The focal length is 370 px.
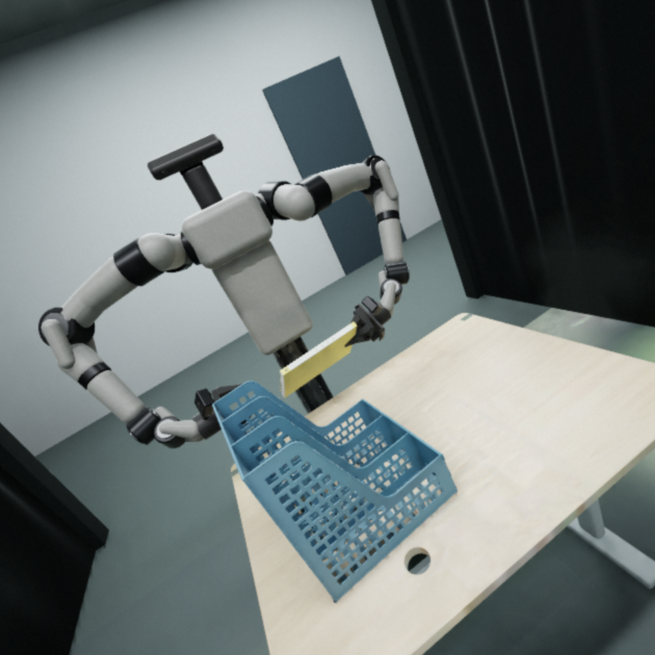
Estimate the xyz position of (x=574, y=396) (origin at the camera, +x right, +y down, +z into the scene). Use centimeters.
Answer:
(45.7, 12.8, 68.3)

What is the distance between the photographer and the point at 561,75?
1.376 m

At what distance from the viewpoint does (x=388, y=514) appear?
2.090 ft

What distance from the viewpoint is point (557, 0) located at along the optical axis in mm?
1277

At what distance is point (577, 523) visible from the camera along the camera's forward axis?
106.3 centimetres

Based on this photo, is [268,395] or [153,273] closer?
[268,395]

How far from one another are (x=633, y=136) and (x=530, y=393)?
1152mm

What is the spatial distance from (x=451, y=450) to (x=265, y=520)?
0.397 m

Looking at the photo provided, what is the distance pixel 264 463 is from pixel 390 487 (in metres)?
0.306

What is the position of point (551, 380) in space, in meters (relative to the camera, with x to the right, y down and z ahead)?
(0.450, 0.106, 0.742)

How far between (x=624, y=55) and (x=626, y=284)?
86.7cm

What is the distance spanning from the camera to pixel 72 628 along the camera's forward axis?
152.6cm

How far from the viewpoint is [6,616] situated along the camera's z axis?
1309mm

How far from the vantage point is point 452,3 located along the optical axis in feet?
5.187

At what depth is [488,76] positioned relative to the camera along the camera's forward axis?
1642 mm

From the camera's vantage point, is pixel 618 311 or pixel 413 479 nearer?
pixel 413 479

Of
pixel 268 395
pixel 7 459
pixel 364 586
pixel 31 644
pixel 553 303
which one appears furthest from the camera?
pixel 553 303

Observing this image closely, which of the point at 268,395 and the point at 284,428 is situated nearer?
the point at 284,428

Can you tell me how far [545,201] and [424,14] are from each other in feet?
3.437

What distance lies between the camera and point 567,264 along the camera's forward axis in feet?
5.914

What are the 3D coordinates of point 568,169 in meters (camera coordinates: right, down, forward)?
(0.996, -0.653, 1.529)

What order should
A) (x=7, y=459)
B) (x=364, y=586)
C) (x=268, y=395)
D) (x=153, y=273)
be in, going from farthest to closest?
(x=7, y=459), (x=153, y=273), (x=268, y=395), (x=364, y=586)

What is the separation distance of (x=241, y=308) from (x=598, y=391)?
2.619 feet
